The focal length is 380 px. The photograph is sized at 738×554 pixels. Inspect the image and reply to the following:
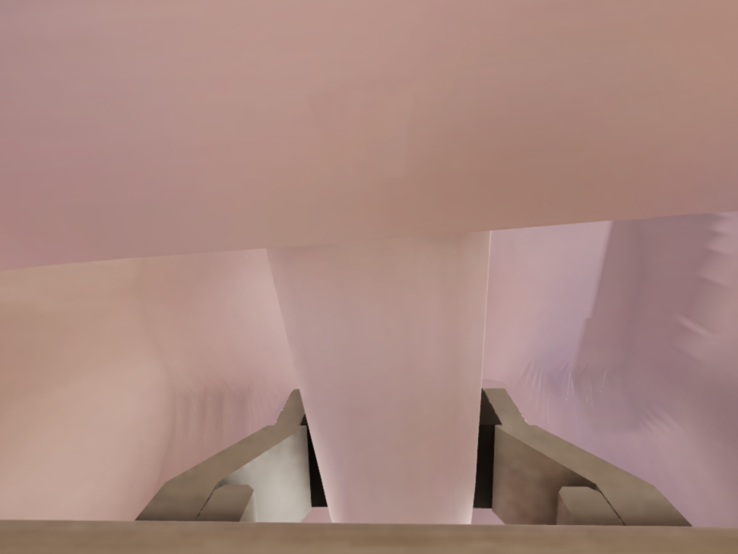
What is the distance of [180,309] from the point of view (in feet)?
0.307

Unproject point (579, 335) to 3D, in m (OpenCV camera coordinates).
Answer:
(0.055, 0.015, 0.097)

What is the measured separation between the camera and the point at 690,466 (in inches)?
3.37

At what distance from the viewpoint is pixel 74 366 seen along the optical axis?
0.080 m

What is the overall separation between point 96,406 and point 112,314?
0.021m

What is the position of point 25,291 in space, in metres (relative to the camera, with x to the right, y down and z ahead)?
(-0.062, 0.003, 0.068)

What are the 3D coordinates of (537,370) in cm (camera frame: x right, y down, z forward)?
(4.6, 2.5, 10.2)

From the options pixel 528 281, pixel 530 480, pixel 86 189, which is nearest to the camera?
pixel 86 189

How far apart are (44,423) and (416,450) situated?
0.246 ft

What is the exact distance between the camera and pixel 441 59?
0.099ft

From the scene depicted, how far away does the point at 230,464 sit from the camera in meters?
0.060

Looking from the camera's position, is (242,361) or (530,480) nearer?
(530,480)

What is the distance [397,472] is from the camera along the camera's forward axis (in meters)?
0.055

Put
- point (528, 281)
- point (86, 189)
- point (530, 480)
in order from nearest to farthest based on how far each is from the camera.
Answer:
point (86, 189) < point (530, 480) < point (528, 281)

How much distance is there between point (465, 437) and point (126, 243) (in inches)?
1.98

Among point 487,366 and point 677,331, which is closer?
point 677,331

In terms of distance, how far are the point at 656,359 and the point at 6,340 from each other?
137 mm

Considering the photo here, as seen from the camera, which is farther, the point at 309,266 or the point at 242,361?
the point at 242,361

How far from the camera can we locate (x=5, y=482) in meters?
0.070

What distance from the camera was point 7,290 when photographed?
0.066 meters

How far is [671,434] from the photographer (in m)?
0.090

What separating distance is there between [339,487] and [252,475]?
0.014 meters
